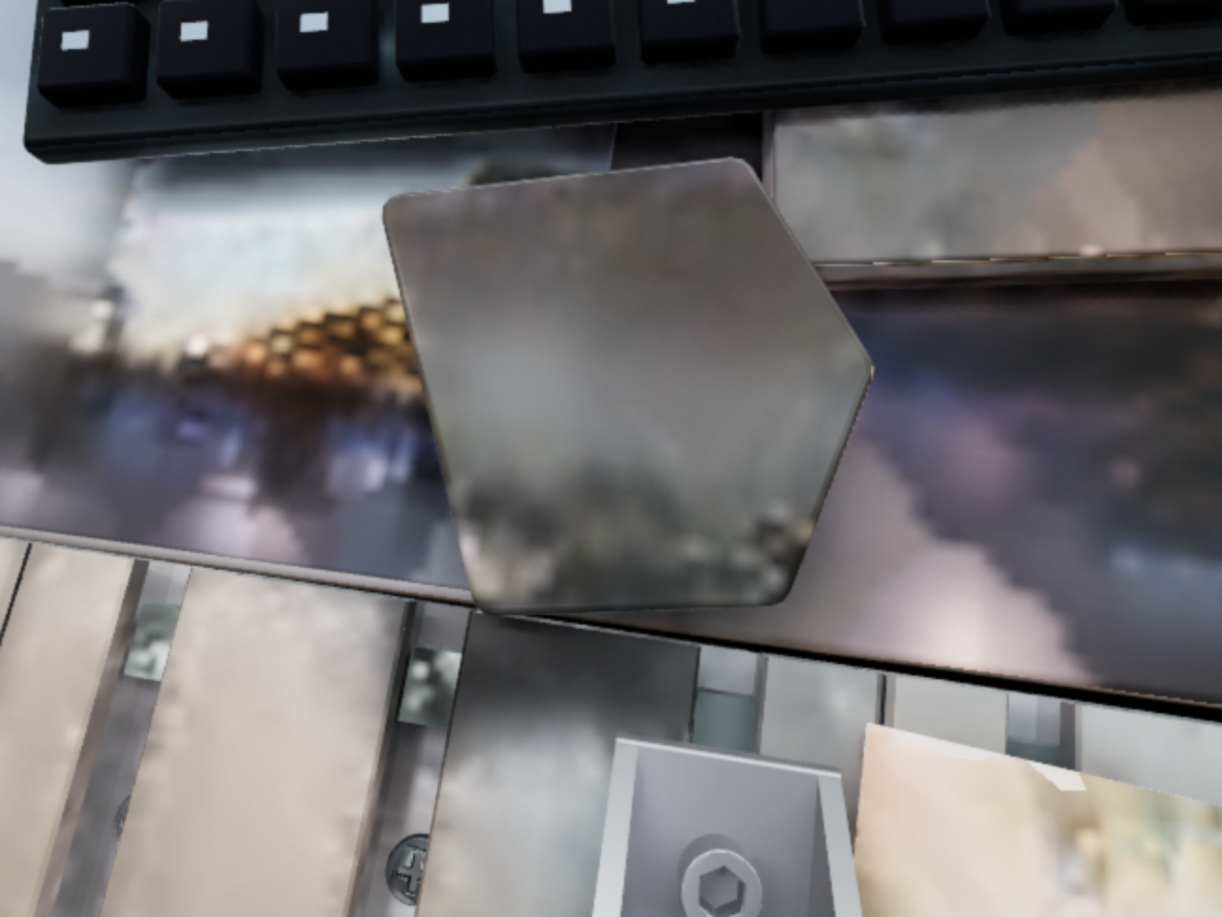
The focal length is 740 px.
gripper opening for the grey angular slab - 5.9 centimeters
